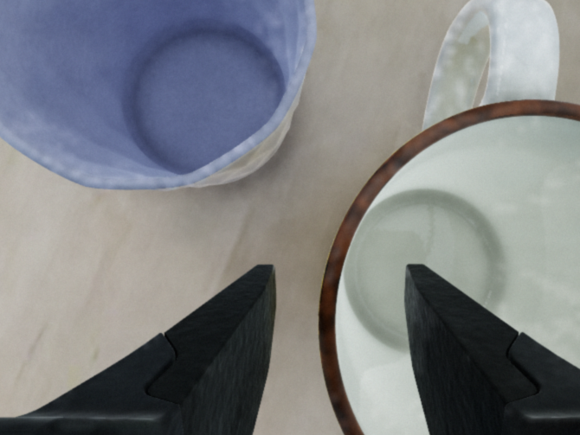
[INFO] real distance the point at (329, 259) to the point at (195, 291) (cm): 12.9
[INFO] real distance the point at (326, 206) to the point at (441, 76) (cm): 7.8
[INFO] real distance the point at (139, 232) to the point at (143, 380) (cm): 16.6
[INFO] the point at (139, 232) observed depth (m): 0.226
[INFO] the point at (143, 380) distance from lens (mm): 67
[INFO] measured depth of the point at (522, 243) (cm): 19.2
